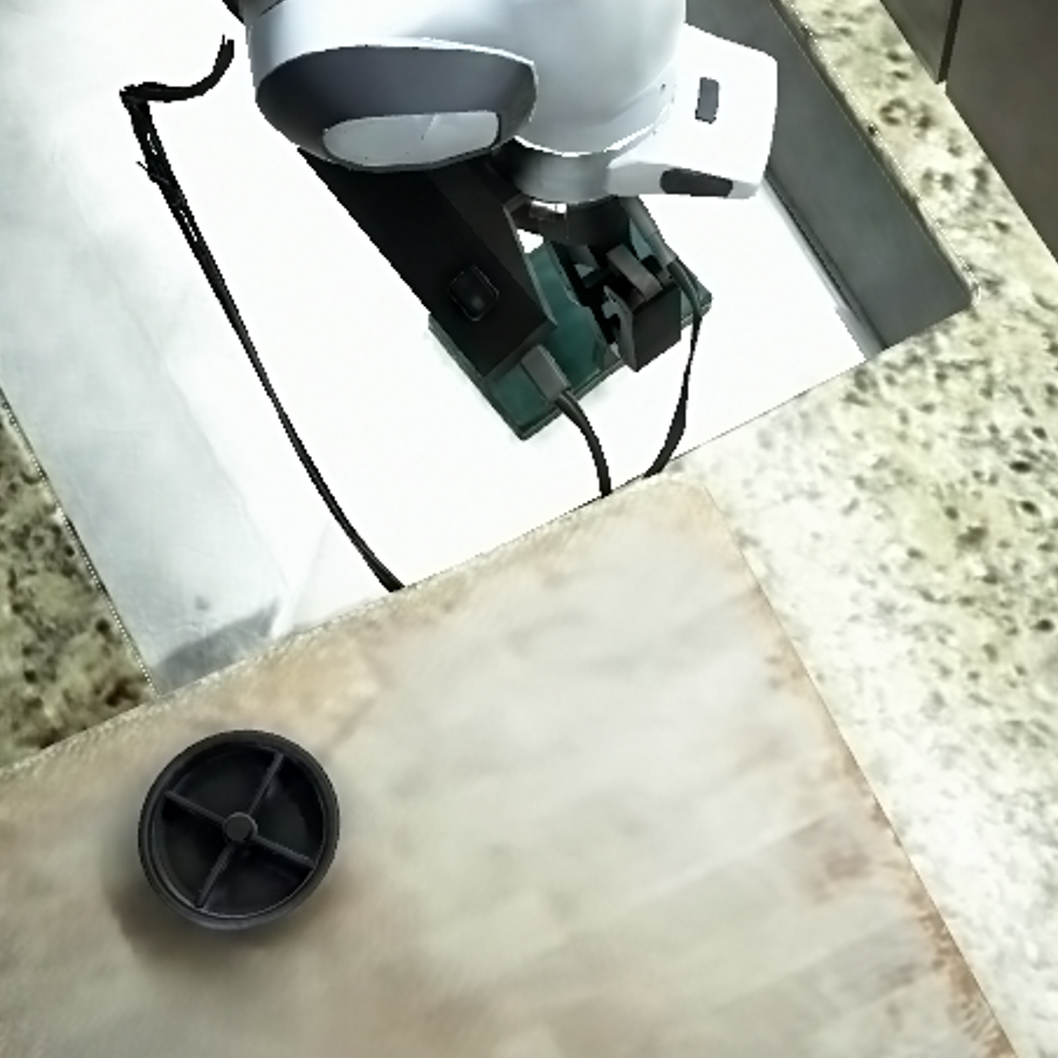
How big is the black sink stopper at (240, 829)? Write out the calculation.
Actual size: about 7.9 cm
Edge pixels: (138, 829), (339, 829)
Size in the image = 339 - 138 = 201 px
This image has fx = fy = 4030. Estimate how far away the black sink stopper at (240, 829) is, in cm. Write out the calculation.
Distance from the camera = focal length * actual size / size in the image = 4030 * 7.9 / 201 = 158.4 cm
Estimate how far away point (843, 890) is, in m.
1.62
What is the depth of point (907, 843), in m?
1.66
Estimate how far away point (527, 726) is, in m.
1.64
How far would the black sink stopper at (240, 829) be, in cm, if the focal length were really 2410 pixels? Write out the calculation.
Distance from the camera = focal length * actual size / size in the image = 2410 * 7.9 / 201 = 94.7 cm
